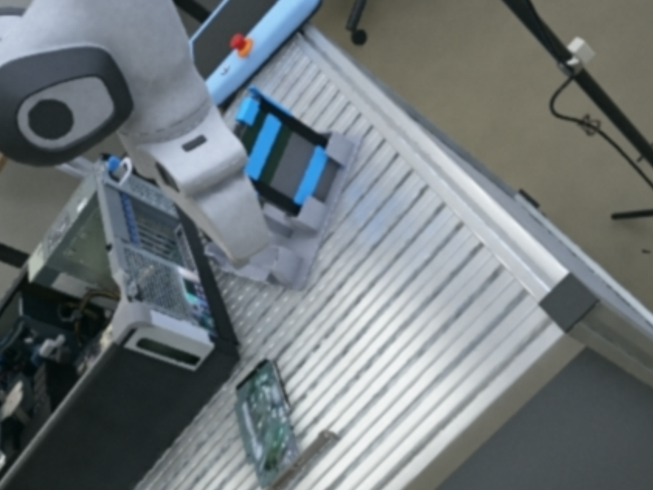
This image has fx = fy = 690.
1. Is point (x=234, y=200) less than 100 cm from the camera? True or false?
true
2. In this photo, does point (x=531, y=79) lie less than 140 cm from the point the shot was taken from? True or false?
false
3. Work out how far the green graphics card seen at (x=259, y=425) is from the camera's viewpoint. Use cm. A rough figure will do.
81 cm
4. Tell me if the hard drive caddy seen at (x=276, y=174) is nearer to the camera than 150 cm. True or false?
true
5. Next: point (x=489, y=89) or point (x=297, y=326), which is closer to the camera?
point (x=297, y=326)
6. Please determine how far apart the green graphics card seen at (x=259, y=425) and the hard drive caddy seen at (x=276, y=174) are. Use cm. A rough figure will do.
31 cm
